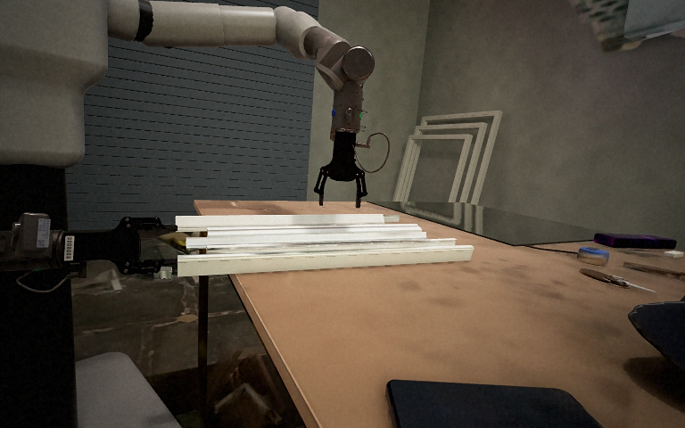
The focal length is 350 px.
Q1. How much distance separates the camera from the long nosed pliers near (668, 274)? Report lengths in centimetres. Digits only.
A1. 64.9

Q2. please estimate depth for the blue tape measure near (590, 253)
Report lengths in centimetres. Digits only.
A2. 69.5

Q3. Depth to the dark purple case near (632, 242), please. Report lengths in centimetres. Digits only.
A3. 87.9

Q4. For this image, determine the depth of the spot at (45, 201). Report lengths in centimetres. Digits only.
A4. 65.0

Q5. Does the camera see the spot at (38, 144) at a greater distance than the spot at (441, 215)? Reply YES or NO.
A5. NO

